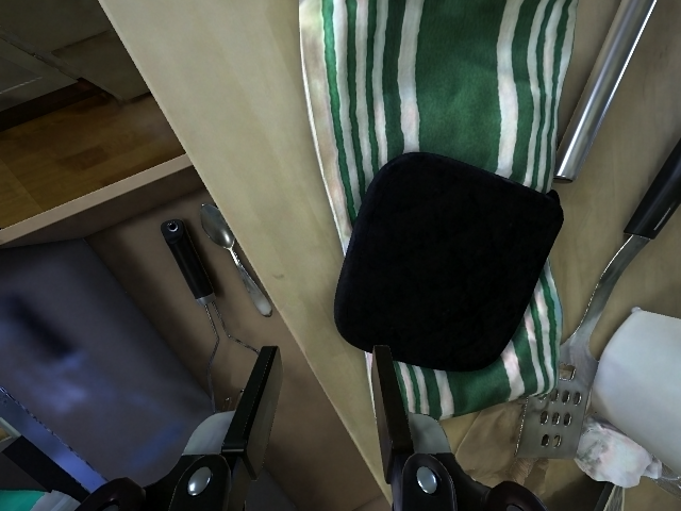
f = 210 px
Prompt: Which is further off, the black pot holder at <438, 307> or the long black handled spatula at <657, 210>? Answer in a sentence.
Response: That's the long black handled spatula.

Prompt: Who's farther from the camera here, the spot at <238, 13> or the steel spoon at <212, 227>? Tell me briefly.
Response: The steel spoon at <212, 227>.

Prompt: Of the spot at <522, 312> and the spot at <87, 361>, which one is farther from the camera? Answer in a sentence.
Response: The spot at <87, 361> is further away.

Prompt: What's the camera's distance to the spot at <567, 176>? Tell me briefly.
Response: 170 millimeters from the camera.

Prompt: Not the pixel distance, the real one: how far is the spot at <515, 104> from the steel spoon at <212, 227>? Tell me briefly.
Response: approx 355 millimeters

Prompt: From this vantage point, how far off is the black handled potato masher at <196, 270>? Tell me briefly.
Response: About 304 millimeters.

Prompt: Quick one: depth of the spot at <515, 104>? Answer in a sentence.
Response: The camera is 143 millimeters from the spot at <515, 104>.

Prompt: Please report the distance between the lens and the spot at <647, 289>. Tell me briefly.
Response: Around 238 millimeters.

